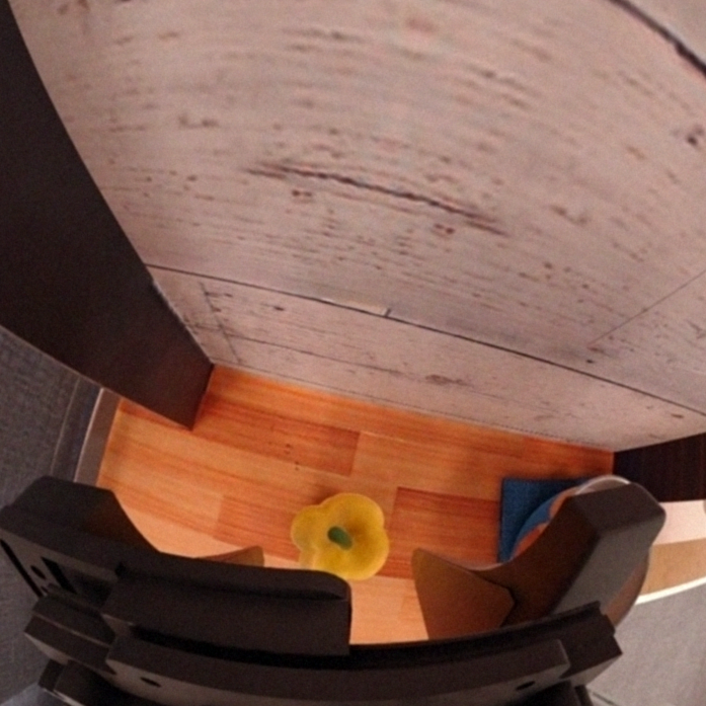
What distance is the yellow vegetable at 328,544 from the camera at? 0.148 metres.
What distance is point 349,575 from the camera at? 0.146 metres.
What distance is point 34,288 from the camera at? 0.060 metres.
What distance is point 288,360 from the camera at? 0.186 metres.
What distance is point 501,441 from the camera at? 0.234 metres.
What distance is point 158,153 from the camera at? 0.064 metres.
